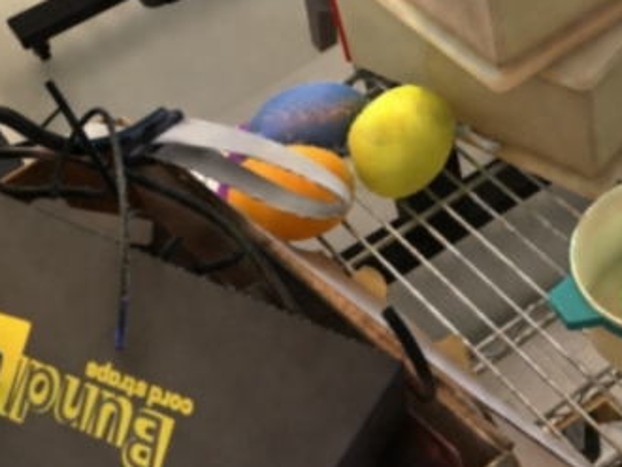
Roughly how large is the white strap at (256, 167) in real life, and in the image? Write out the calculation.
True span ≈ 10.0 cm
Endpoints: (166, 131), (350, 205)
Span in the image = √((350 − 166)² + (205 − 131)²) = 198 px
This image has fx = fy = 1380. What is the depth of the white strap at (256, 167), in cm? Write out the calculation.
Depth = focal length × true span / span in the image = 1380 × 10.0 / 198 = 69.7 cm
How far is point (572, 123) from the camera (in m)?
0.903
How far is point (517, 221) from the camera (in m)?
1.885
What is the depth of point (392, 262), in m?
1.744
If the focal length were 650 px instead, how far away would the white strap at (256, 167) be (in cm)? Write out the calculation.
Depth = focal length × true span / span in the image = 650 × 10.0 / 198 = 32.8 cm
